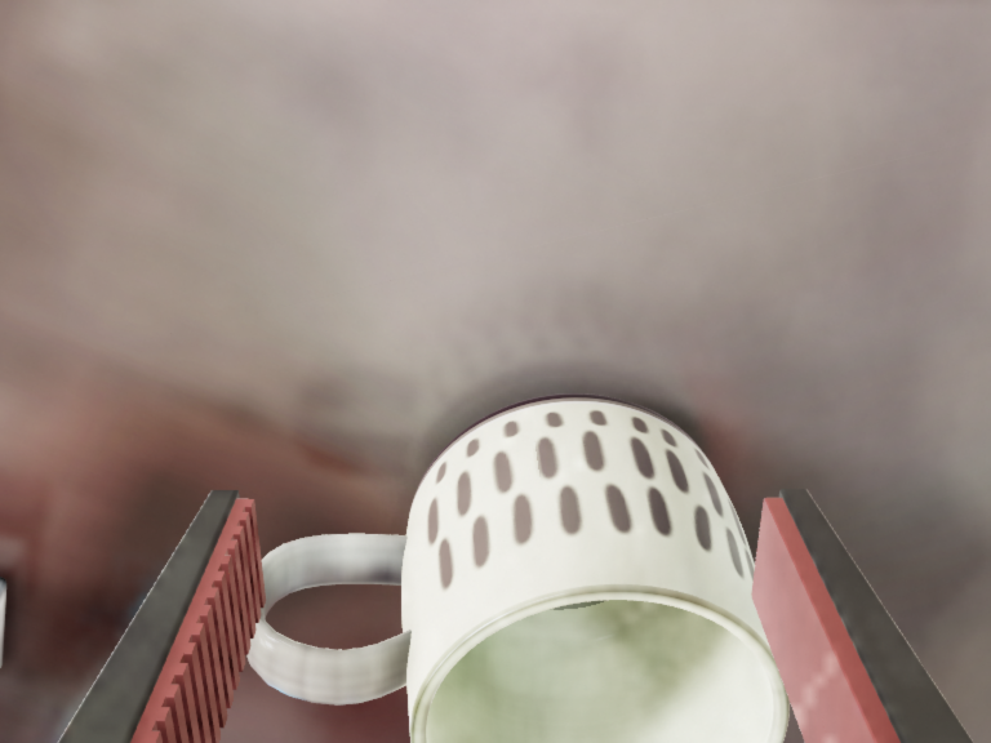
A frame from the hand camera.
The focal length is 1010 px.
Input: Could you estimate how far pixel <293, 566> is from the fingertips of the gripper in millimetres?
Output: 123
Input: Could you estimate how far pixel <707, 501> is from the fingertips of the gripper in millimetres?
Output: 100
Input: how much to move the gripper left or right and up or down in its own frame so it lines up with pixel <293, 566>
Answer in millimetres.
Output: left 61, down 71
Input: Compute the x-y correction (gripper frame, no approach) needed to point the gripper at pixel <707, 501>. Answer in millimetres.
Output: right 55, down 44
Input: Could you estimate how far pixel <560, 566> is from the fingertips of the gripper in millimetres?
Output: 54
